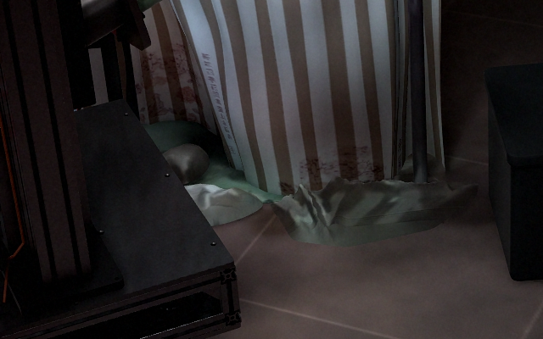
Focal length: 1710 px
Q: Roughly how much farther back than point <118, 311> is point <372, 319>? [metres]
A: ~0.48 metres
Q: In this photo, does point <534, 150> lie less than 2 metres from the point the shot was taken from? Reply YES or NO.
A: NO
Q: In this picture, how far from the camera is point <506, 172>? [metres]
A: ~3.19 metres
